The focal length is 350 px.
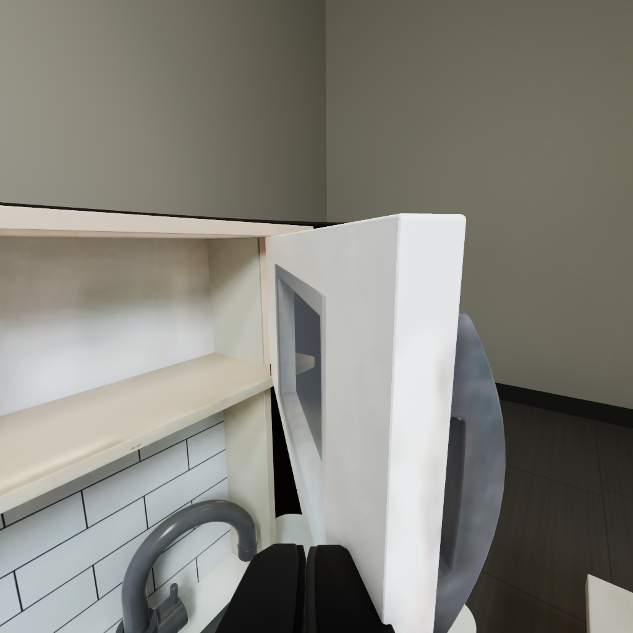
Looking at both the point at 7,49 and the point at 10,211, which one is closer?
the point at 10,211

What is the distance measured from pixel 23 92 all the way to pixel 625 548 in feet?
8.051

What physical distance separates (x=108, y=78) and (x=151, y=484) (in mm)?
1654

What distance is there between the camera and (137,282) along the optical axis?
0.314m

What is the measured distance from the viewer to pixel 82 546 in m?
0.295

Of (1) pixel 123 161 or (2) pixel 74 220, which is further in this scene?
(1) pixel 123 161

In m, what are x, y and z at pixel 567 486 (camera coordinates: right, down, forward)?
(0.985, 0.668, 1.363)

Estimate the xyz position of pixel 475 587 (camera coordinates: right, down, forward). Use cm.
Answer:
(44.2, 75.3, 96.6)

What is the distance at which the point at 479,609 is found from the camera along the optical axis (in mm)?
909

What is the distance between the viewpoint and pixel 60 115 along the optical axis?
126.6cm

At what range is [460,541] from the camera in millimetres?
85

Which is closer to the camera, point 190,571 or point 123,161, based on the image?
point 190,571

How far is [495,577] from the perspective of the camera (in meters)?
0.996

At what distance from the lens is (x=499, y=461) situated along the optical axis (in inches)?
3.22

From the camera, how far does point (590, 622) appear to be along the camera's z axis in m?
0.464

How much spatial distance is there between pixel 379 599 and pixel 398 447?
0.030m

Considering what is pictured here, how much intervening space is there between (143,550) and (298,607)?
31.7 centimetres
